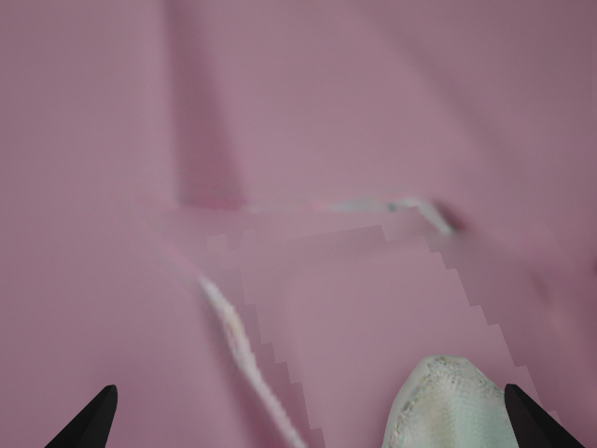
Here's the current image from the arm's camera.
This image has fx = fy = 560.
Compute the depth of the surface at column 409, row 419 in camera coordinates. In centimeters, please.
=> about 22.3 centimeters
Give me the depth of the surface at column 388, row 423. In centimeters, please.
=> about 23.7 centimeters
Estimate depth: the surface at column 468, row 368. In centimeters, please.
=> about 23.0 centimeters
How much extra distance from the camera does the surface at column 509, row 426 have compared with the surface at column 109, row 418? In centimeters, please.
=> about 8.1 centimeters
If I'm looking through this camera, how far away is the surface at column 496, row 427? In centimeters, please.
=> about 21.9 centimeters
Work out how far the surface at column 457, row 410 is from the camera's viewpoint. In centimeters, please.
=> about 21.7 centimeters
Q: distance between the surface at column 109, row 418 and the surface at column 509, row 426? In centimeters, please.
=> about 15.9 centimeters
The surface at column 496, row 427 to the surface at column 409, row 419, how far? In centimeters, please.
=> about 3.4 centimeters
